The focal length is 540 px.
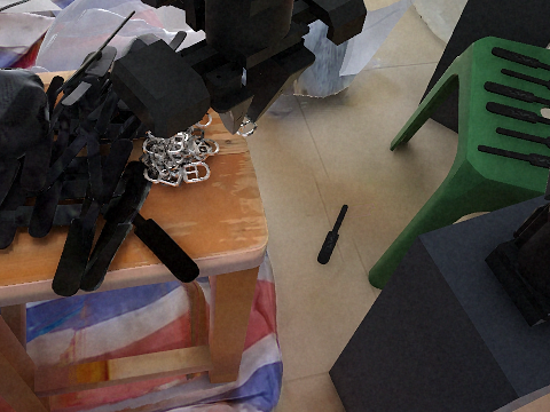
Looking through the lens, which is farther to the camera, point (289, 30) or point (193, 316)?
point (193, 316)

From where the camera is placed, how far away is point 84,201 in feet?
1.379

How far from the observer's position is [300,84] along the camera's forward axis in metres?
0.977

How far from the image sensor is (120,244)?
16.16 inches

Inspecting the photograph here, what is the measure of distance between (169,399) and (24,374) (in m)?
0.193

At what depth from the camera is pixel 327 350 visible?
80.1cm

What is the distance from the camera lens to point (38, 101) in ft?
1.429

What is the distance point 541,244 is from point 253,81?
241 millimetres

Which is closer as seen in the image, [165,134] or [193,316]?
[165,134]

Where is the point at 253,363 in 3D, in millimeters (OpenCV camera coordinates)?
(-30, 221, 759)

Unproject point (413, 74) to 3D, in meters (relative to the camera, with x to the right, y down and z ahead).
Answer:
(0.288, -0.275, 1.155)

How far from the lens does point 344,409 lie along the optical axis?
29.83 inches

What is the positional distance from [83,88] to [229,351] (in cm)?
35.3

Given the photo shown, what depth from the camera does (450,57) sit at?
38.27 inches

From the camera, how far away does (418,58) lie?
118.5 cm

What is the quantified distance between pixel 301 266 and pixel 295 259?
0.052 feet

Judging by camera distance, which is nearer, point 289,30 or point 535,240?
point 289,30

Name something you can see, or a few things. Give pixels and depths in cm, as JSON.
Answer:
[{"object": "strap", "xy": [495, 86], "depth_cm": 73.6}]
